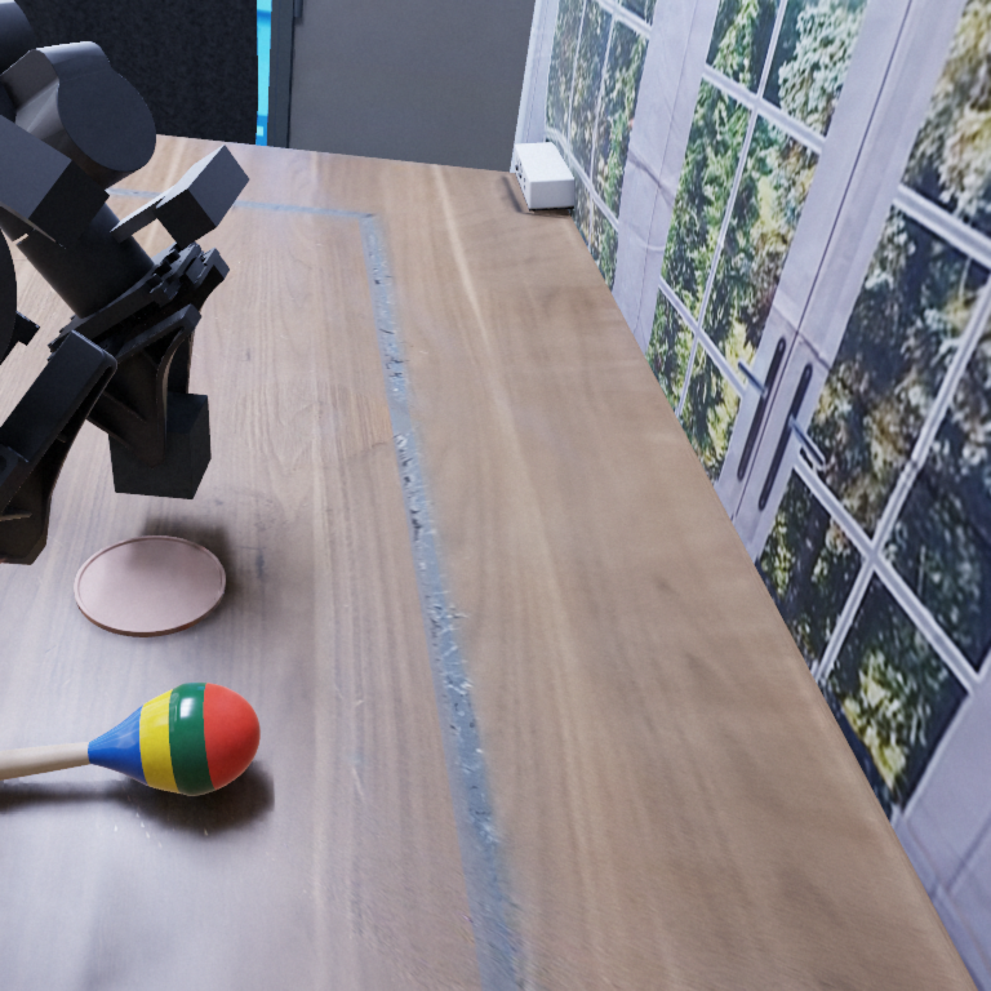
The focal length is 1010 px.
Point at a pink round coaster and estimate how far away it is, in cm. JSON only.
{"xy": [133, 598], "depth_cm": 65.0}
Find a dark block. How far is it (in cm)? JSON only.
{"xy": [192, 420], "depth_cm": 66.4}
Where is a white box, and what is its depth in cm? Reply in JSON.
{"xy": [532, 164], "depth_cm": 135.1}
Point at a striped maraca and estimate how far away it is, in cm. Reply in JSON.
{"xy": [203, 738], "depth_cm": 51.3}
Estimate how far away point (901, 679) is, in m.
0.62
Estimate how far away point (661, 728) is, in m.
0.64
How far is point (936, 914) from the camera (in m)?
0.56
